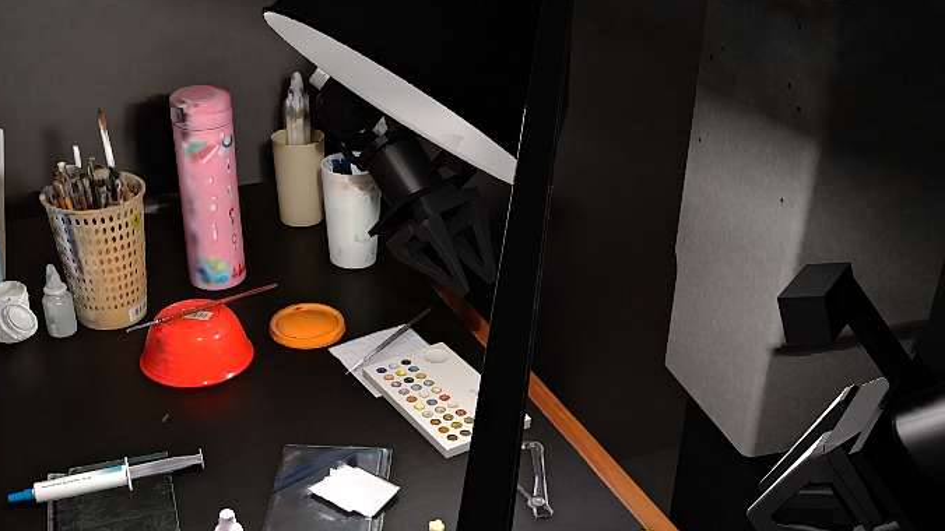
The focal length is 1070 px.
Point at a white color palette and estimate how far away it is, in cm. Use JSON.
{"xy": [407, 386], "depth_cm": 102.7}
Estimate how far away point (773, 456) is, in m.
0.998
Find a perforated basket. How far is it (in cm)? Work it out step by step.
Location: (102, 255)
Opposite edges: (54, 236), (143, 207)
Size in the image = √((143 − 54)² + (236 − 207)²) = 94 px
Real size ≈ 9.3 cm
Distance from the camera = focal length × real size / size in the image = 1070 × 9.3 / 94 = 105.9 cm
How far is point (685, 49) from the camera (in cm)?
178.4
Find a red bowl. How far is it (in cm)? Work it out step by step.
Location: (203, 350)
Opposite edges: (139, 367), (245, 336)
Size in the image = √((245 − 139)² + (367 − 336)²) = 110 px
Real size ≈ 10.9 cm
Distance from the camera = focal length × real size / size in the image = 1070 × 10.9 / 110 = 106.0 cm
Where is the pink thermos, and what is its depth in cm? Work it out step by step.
Location: (221, 238)
Opposite edges: (181, 208), (238, 203)
Size in the image = √((238 − 181)² + (208 − 203)²) = 57 px
Real size ≈ 6.2 cm
Distance from the camera = focal length × real size / size in the image = 1070 × 6.2 / 57 = 116.4 cm
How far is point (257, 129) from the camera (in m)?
1.558
